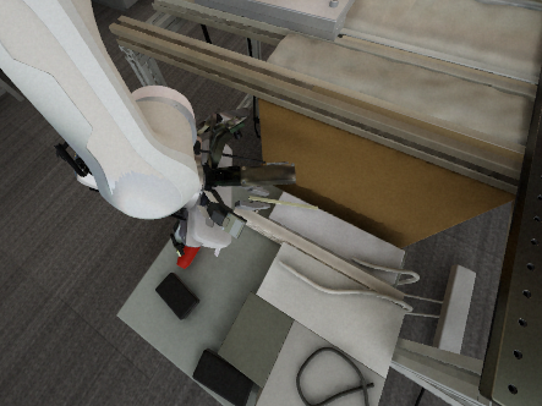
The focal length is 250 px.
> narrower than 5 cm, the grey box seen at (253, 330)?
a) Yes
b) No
b
